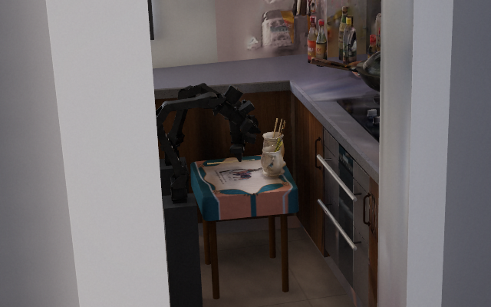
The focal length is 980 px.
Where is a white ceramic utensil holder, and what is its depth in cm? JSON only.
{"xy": [271, 160], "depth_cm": 436.3}
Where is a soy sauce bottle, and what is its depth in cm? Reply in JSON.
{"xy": [322, 50], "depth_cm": 493.9}
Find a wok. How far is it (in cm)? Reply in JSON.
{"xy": [373, 72], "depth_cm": 423.9}
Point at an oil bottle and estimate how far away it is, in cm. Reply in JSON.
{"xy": [350, 39], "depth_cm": 486.8}
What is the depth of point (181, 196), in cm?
416.8
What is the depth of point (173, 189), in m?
4.158
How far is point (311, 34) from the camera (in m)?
4.985
